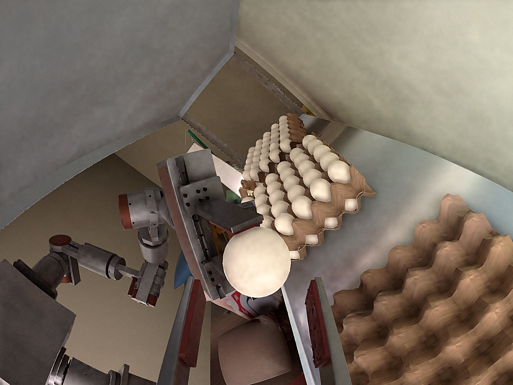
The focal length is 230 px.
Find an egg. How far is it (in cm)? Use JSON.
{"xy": [267, 259], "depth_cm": 11.2}
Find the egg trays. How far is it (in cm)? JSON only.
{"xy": [310, 241], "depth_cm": 41.8}
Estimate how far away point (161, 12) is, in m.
0.213
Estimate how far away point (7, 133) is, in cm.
10.4
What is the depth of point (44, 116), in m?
0.148
